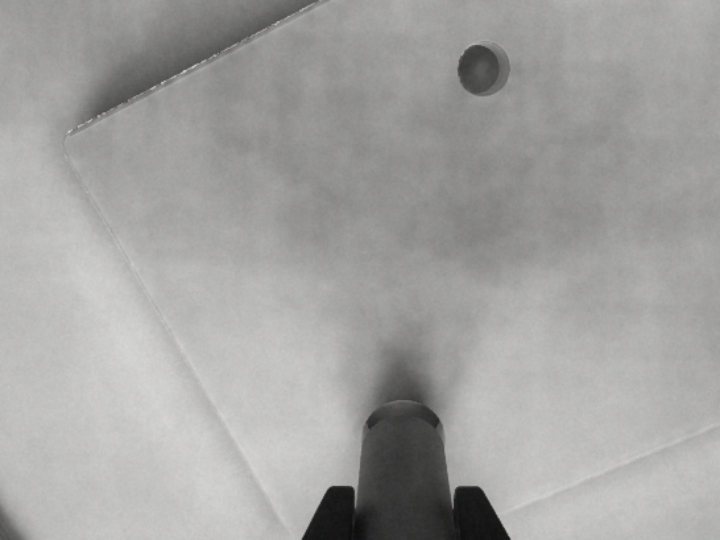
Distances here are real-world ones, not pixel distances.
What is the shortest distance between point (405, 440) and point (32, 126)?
3.77 inches

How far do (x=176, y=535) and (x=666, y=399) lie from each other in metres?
0.11

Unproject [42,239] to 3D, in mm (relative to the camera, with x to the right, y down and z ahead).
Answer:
(-65, -6, 165)

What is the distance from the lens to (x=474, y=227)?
14.7 centimetres

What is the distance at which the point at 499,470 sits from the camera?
0.519 feet

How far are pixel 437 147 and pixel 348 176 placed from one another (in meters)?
0.02

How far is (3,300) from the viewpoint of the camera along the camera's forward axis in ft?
0.55

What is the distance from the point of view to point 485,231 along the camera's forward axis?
5.79 inches

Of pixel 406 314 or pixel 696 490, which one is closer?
pixel 406 314

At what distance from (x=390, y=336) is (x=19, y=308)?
0.08 meters

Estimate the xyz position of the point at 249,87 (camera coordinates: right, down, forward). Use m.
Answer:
(-0.020, -0.032, 0.143)

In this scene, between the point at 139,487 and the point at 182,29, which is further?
the point at 139,487

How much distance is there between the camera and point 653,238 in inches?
5.75

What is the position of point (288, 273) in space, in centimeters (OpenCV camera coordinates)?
(-1.4, 0.1, 15.1)

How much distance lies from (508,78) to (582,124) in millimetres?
16

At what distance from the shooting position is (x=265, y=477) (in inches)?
6.33

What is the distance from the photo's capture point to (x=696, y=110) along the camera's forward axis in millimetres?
140

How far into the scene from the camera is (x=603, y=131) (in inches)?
5.59

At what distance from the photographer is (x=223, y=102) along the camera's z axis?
5.66 inches

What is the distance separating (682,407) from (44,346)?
0.438ft

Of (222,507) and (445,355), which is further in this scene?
(222,507)
